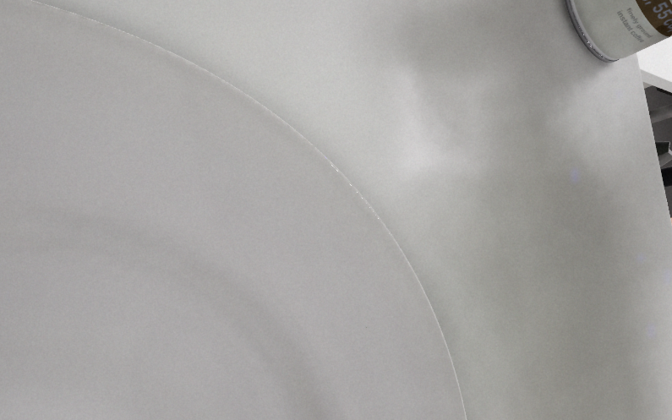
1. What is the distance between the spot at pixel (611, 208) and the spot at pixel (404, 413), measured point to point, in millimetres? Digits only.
204
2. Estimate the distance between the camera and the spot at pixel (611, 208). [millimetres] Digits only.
244
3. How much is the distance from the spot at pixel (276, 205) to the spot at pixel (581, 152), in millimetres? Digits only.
209
